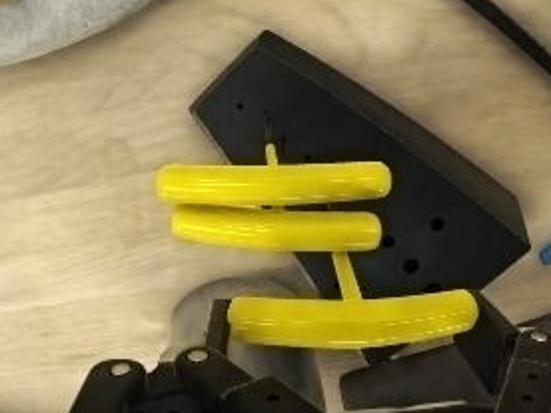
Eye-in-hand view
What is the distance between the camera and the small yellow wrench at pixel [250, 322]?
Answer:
13.3 centimetres
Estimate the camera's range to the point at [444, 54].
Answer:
25.0 centimetres
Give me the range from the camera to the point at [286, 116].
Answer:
24.2 centimetres
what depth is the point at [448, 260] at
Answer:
26.7 centimetres
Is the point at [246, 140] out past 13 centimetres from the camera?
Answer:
yes
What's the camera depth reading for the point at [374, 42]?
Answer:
24.5 centimetres
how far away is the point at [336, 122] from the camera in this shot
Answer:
24.2 centimetres
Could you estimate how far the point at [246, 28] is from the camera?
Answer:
23.7 centimetres
